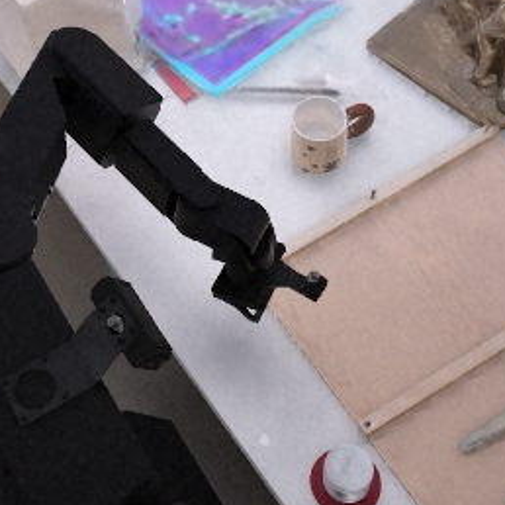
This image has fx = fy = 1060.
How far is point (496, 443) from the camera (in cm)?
137.6
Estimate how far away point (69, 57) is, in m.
1.362
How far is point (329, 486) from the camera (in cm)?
133.8
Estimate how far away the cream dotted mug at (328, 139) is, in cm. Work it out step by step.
True size ≈ 11.5 cm
Endpoints: (323, 173), (336, 100)
Size in the image = √((336 − 323)² + (173 − 100)²) = 74 px
Distance from the camera = focal length × true size / size in the image = 1060 × 11.5 / 74 = 164.7 cm
